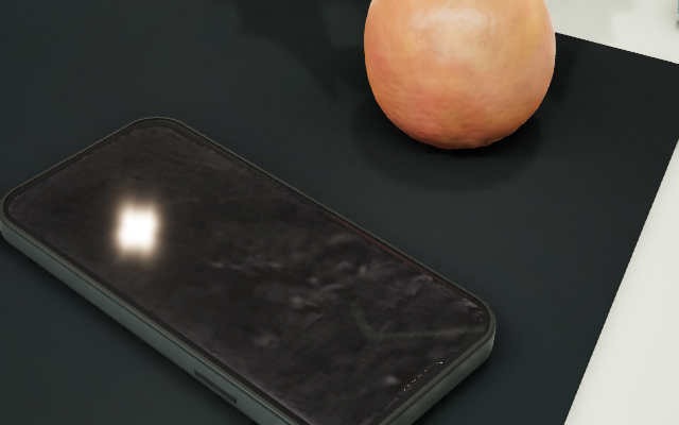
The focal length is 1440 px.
Figure out whether the smartphone at (164, 243) or the surface at (295, 31) is nearer the camera. smartphone at (164, 243)
Figure out whether the surface at (379, 3) or the surface at (643, 419) is nearer the camera. surface at (643, 419)
Figure out whether the surface at (481, 419) or the surface at (604, 54) is nearer the camera. surface at (481, 419)
